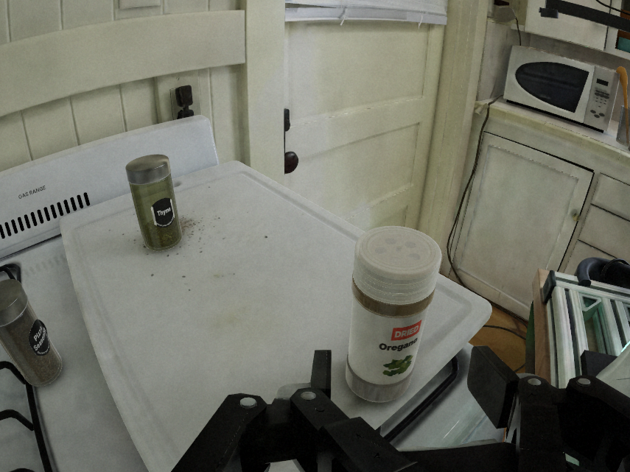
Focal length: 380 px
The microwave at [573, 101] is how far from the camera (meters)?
I'd estimate 1.154 meters.
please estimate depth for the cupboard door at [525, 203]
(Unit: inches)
I'd say 53.2 inches.
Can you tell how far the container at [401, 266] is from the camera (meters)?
I'd say 0.169 meters.
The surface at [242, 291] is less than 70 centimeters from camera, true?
yes
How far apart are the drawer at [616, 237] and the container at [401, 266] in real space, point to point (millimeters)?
About 1411 millimeters, straight-line.
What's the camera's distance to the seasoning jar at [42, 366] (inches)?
Around 9.8 inches.
